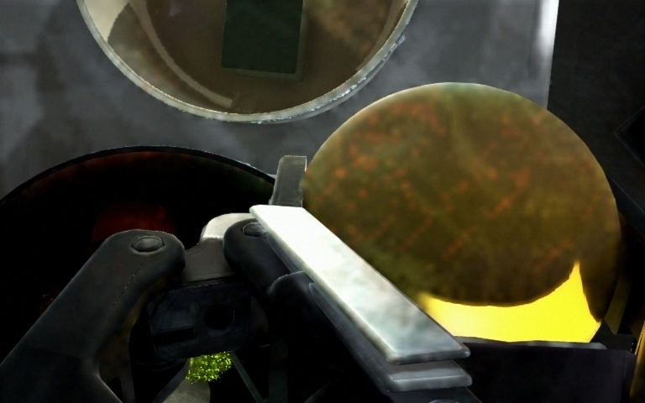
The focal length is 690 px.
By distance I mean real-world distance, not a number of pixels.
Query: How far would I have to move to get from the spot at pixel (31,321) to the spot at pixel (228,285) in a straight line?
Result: Around 8.0 inches, point to point.
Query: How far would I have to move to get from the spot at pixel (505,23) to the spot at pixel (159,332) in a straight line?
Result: Around 9.6 inches, point to point.
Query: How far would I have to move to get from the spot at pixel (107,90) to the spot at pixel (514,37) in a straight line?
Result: Around 7.5 inches, point to point.
